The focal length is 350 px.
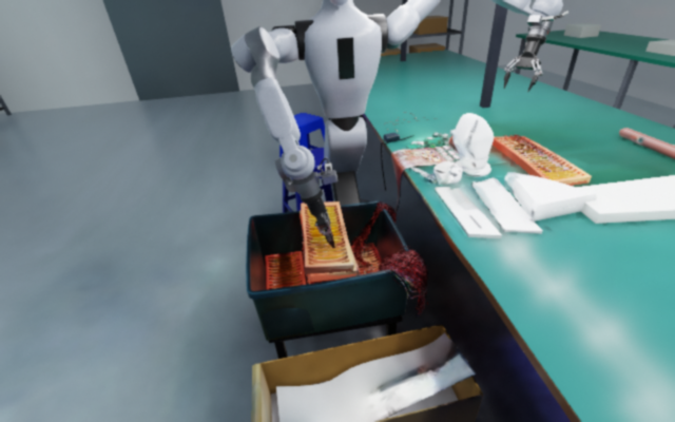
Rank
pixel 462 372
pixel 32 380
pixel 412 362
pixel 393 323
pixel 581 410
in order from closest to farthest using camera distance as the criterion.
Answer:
pixel 581 410, pixel 462 372, pixel 412 362, pixel 393 323, pixel 32 380

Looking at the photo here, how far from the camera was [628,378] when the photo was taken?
58.7 centimetres

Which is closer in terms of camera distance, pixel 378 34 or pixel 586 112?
pixel 378 34

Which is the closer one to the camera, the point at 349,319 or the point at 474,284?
the point at 349,319

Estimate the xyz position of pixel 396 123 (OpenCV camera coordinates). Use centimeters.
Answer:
(28.9, -43.0, 171.2)

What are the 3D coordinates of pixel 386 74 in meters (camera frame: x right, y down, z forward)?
(0.376, -1.047, 2.653)

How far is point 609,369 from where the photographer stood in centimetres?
60.2

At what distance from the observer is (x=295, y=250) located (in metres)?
1.459

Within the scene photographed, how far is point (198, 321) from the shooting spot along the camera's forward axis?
1727 millimetres

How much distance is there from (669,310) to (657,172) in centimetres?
69.8

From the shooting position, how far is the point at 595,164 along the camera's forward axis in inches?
48.65

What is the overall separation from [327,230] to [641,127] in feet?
4.837

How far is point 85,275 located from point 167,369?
99.0 cm

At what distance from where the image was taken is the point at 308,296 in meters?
1.076

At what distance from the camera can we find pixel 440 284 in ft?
6.027

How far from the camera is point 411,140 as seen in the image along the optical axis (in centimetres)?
151.8

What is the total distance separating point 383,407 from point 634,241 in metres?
0.819
